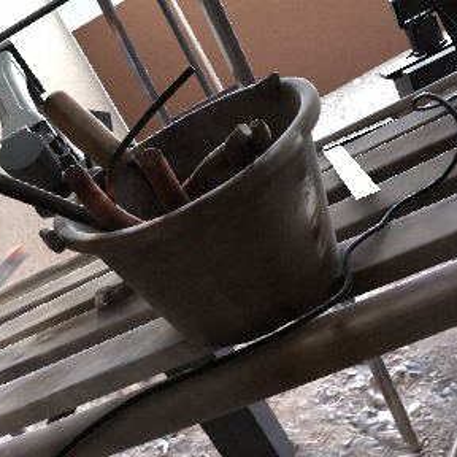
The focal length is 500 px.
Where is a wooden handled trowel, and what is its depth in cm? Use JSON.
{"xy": [103, 142], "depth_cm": 48.5}
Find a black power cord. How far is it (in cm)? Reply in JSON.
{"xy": [267, 340], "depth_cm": 37.5}
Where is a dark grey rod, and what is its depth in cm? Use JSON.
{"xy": [62, 205], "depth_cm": 39.2}
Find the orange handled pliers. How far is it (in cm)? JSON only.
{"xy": [91, 191], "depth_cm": 29.6}
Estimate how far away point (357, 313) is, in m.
0.362
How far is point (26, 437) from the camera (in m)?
0.429
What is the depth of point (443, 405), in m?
1.388
